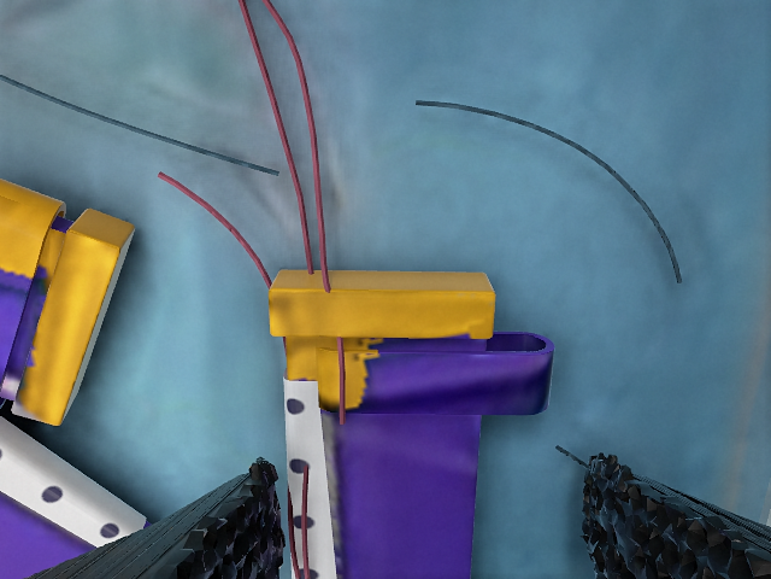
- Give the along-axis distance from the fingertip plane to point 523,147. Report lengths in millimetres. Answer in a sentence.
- Measured along the approach axis, the fingertips are short of point 523,147 by 14 mm.
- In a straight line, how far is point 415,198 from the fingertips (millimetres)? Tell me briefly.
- The distance separating point 415,198 from the fingertips is 50 mm.
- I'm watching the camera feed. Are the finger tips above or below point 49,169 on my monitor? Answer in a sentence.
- In the 2D image, the finger tips are below point 49,169.
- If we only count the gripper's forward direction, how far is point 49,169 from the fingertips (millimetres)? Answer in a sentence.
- Counting only the direction the gripper points, point 49,169 is ahead of the jaw tips by 14 mm.
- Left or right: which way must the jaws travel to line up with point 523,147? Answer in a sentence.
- To line up with point 523,147, the gripper must shift right.
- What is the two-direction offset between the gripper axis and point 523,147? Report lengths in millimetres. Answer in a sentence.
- It's 14 mm to the right and 56 mm up in the gripper's frame.
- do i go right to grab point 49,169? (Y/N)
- N
